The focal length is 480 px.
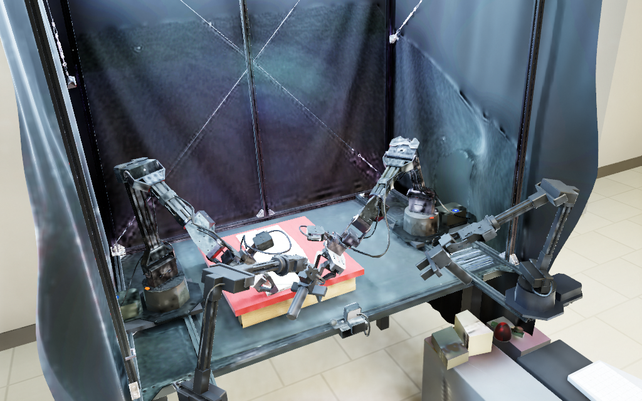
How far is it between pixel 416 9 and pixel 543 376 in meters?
1.330

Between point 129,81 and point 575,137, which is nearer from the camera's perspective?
point 575,137

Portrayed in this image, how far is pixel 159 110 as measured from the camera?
169.6 cm

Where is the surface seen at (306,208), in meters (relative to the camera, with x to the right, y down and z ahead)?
(-0.063, 0.034, 2.074)

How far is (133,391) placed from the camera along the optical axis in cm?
115.4

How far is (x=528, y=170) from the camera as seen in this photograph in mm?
1498

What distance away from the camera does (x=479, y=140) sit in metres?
1.775

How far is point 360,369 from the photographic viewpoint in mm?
2249

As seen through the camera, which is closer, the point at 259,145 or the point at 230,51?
the point at 230,51

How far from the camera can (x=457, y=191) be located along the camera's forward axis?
1.902 metres

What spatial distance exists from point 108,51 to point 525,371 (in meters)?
1.681

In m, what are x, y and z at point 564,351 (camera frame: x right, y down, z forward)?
(0.803, 0.499, 1.591)

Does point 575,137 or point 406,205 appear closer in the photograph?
point 575,137

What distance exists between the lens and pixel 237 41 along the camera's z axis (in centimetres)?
172.7

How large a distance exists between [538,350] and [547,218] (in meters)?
0.453

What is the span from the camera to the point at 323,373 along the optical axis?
88.27 inches

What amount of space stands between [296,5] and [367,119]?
0.560 metres

